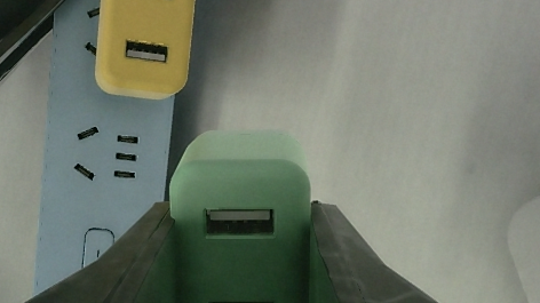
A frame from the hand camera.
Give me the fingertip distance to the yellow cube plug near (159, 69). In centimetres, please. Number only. 9
